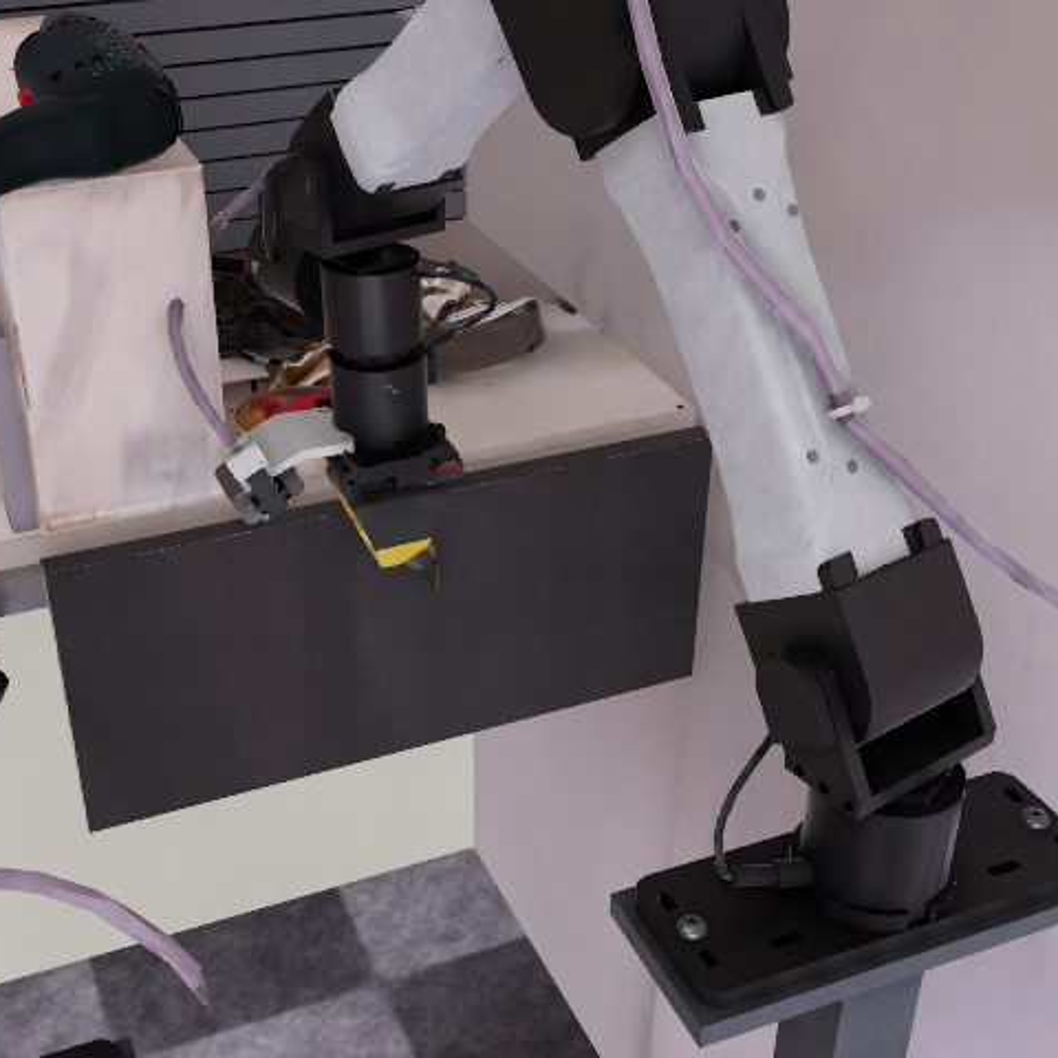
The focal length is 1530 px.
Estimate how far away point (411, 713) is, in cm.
106.4
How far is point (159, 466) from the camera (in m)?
0.94
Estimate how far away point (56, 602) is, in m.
0.92
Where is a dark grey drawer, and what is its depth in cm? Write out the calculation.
Position in the image: (523, 598)
Endpoints: (64, 695), (700, 567)
Span in pixels = √((700 - 64)² + (695 - 567)²) = 649 px
Physical span ≈ 45.0 cm
Depth = focal length × physical span / span in pixels = 1530 × 45.0 / 649 = 106.1 cm
